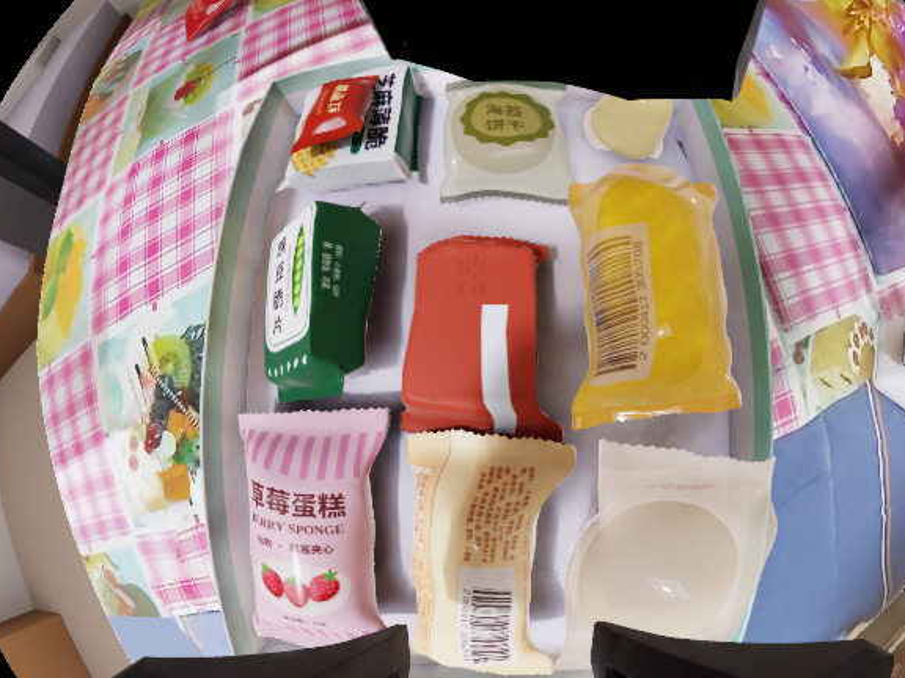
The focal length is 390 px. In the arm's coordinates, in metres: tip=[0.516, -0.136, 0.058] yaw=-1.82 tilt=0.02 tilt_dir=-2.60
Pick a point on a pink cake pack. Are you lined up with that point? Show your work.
Pink cake pack: pixel (293, 517)
Going straight down, the gripper lands at: (498, 611)
Offset right in the image ≈ -0.071 m
Offset up in the image ≈ 0.028 m
Image right, in the arm's axes = (cos(yaw), sin(yaw)) = (cos(-1.82), sin(-1.82)) = (-0.247, -0.969)
Image up, in the arm's axes = (-sin(yaw), cos(yaw)) = (0.969, -0.247)
Move = offset right × image right + offset up × image up = -0.071 × (-0.247, -0.969) + 0.028 × (0.969, -0.247) = (0.045, 0.062) m
Goal = tip + move = (0.516, -0.136) + (0.045, 0.062) = (0.561, -0.074) m
Distance to move = √(0.045² + 0.062²) = 0.077 m
Lined up (within 0.02 m)? 0.077 ≥ 0.02, so no
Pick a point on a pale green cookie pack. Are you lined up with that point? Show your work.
Pale green cookie pack: pixel (522, 132)
Going straight down, the gripper lands at: (498, 611)
Offset right in the image ≈ 0.011 m
Offset up in the image ≈ 0.184 m
Image right, in the arm's axes = (cos(yaw), sin(yaw)) = (cos(-1.82), sin(-1.82)) = (-0.247, -0.969)
Image up, in the arm's axes = (-sin(yaw), cos(yaw)) = (0.969, -0.247)
Move = offset right × image right + offset up × image up = 0.011 × (-0.247, -0.969) + 0.184 × (0.969, -0.247) = (0.176, -0.056) m
Goal = tip + move = (0.516, -0.136) + (0.176, -0.056) = (0.692, -0.192) m
Distance to move = √(0.176² + (-0.056)²) = 0.185 m
Lined up (within 0.02 m)? 0.185 ≥ 0.02, so no
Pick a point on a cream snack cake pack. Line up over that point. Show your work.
Cream snack cake pack: pixel (478, 622)
Going straight down, the gripper lands at: (498, 611)
Offset right in the image ≈ -0.007 m
Offset up in the image ≈ -0.004 m
Image right, in the arm's axes = (cos(yaw), sin(yaw)) = (cos(-1.82), sin(-1.82)) = (-0.247, -0.969)
Image up, in the arm's axes = (-sin(yaw), cos(yaw)) = (0.969, -0.247)
Move = offset right × image right + offset up × image up = -0.007 × (-0.247, -0.969) + (-0.004) × (0.969, -0.247) = (-0.002, 0.008) m
Goal = tip + move = (0.516, -0.136) + (-0.002, 0.008) = (0.514, -0.128) m
Distance to move = √((-0.002)² + 0.008²) = 0.008 m
Already lined up (within 0.02 m)? 0.008 < 0.02, so yes
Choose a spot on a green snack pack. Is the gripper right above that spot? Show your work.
Green snack pack: pixel (327, 292)
Going straight down, the gripper lands at: (498, 611)
Offset right in the image ≈ -0.058 m
Offset up in the image ≈ 0.106 m
Image right, in the arm's axes = (cos(yaw), sin(yaw)) = (cos(-1.82), sin(-1.82)) = (-0.247, -0.969)
Image up, in the arm's axes = (-sin(yaw), cos(yaw)) = (0.969, -0.247)
Move = offset right × image right + offset up × image up = -0.058 × (-0.247, -0.969) + 0.106 × (0.969, -0.247) = (0.117, 0.030) m
Goal = tip + move = (0.516, -0.136) + (0.117, 0.030) = (0.633, -0.106) m
Distance to move = √(0.117² + 0.030²) = 0.121 m
Lined up (within 0.02 m)? 0.121 ≥ 0.02, so no
